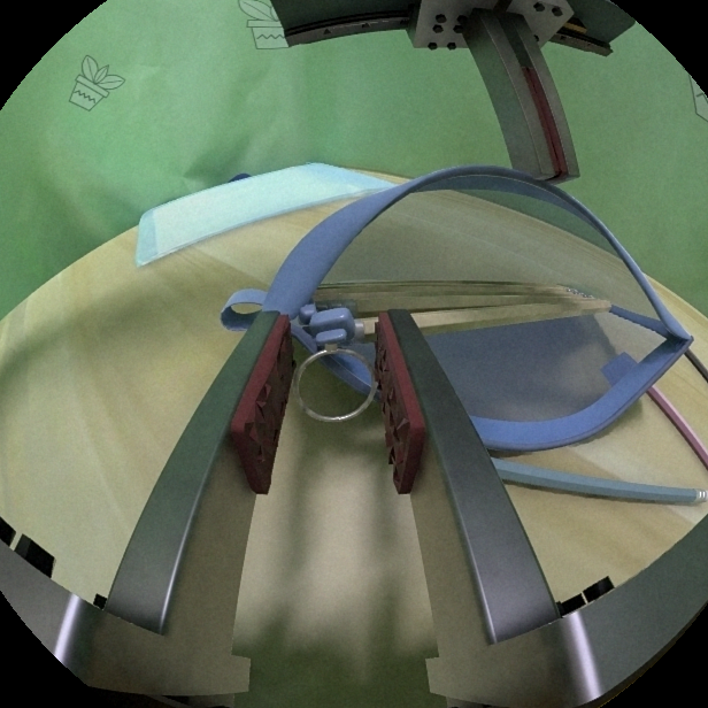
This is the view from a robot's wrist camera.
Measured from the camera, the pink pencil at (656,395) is 11.3 cm away.
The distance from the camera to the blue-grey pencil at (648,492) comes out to 7.6 cm.
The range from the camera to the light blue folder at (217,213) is 29.3 cm.
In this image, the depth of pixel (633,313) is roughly 12.4 cm.
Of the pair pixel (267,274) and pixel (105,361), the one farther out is pixel (267,274).
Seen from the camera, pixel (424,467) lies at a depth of 3.7 cm.
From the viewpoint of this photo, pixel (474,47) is 5.8 cm away.
